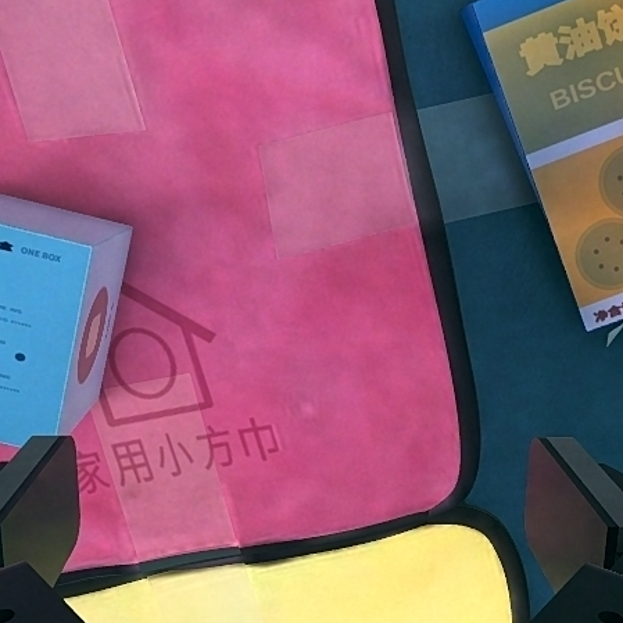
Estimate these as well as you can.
Q1. What depth would a depth sensor at the camera report for the surface at (487, 494)? [inches] Return JSON.
A1. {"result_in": 15.5}

Q2. What distance separates the surface at (476, 42) from the camera? [inches] Return JSON.
A2. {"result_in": 13.5}

Q3. So how far away from us is the surface at (182, 326) in this picture? [inches] Return JSON.
A3. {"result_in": 14.6}

Q4. distance from the surface at (478, 207) to the surface at (96, 521)? [inches] Return JSON.
A4. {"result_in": 9.5}

